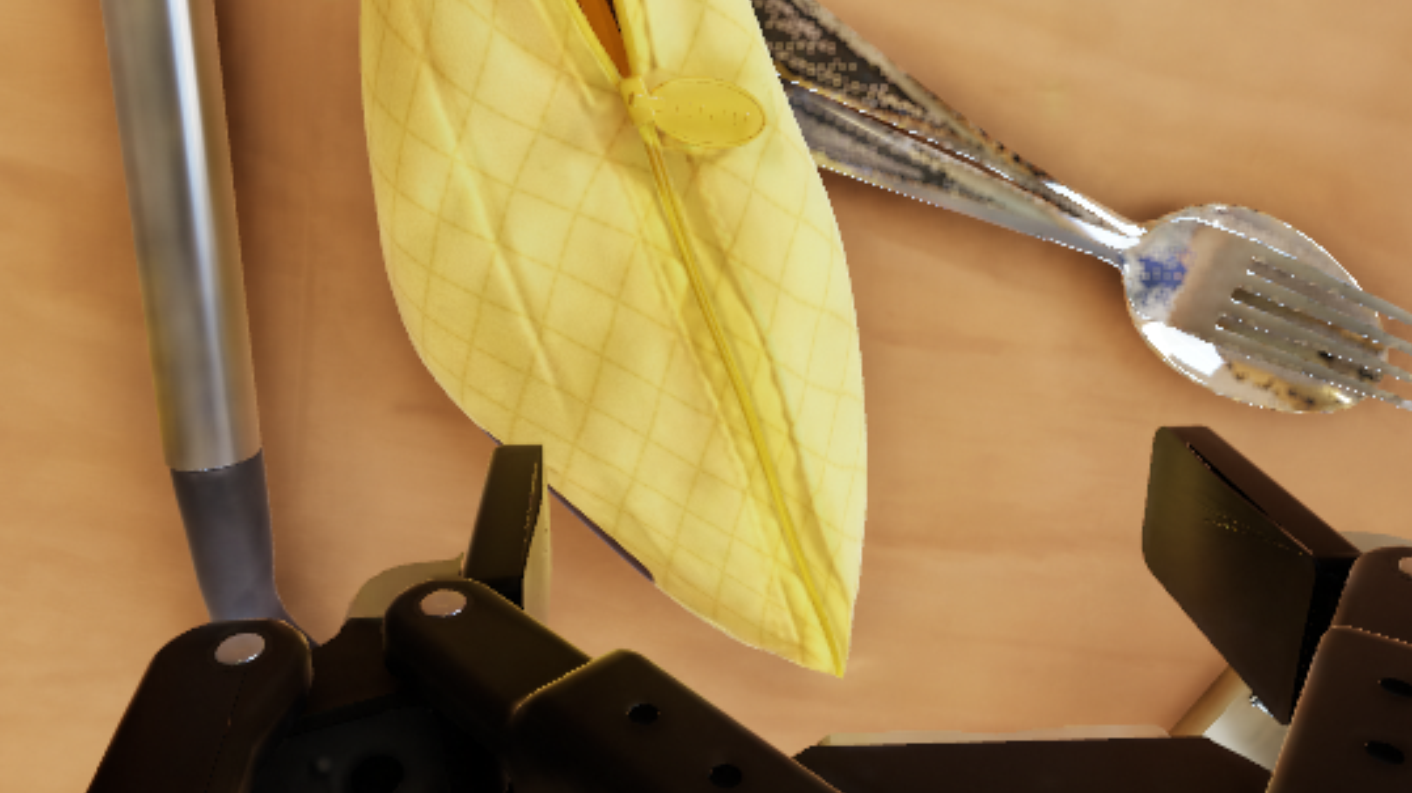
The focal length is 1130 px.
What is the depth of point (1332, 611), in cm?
12.1
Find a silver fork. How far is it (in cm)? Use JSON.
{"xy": [1169, 270], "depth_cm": 26.0}
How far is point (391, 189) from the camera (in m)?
0.21
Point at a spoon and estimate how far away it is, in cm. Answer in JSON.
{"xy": [829, 64], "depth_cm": 24.9}
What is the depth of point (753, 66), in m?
0.21
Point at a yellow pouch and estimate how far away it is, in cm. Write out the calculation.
Position in the image: (656, 205)
Edge pixels: (372, 177), (764, 47)
Span in pixels = sqrt((764 - 372)^2 + (177 - 47)^2) = 413 px
True span ≈ 7.6 cm
Distance = focal length * true span / span in pixels = 1130 * 7.6 / 413 = 20.8 cm
